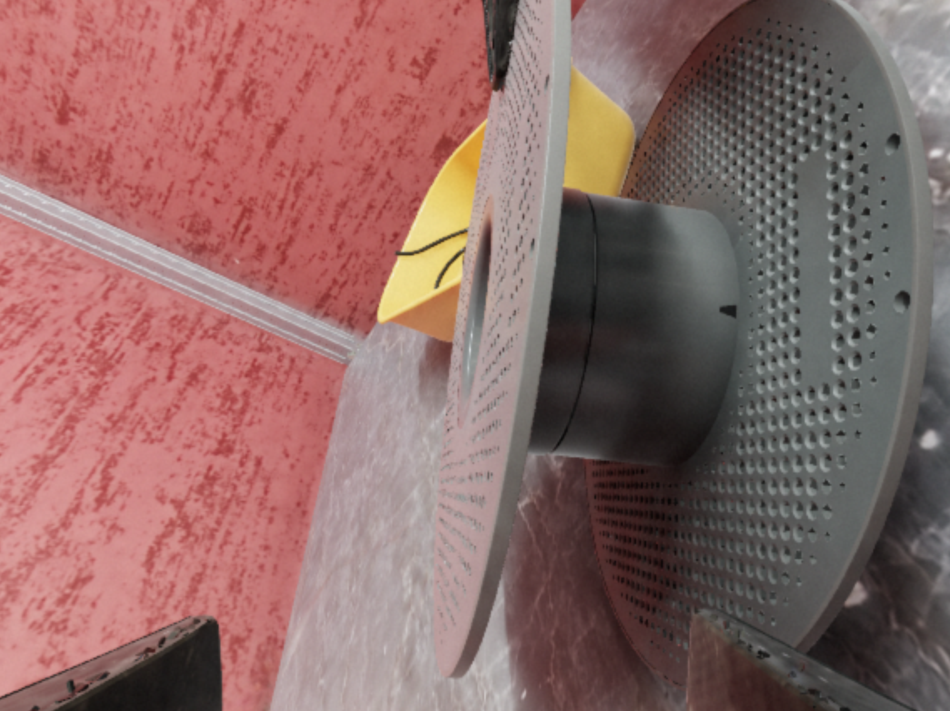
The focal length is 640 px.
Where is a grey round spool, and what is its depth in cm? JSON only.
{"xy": [775, 296], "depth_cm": 14.9}
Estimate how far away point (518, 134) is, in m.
0.142
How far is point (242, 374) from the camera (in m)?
0.829
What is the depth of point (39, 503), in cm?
57.2
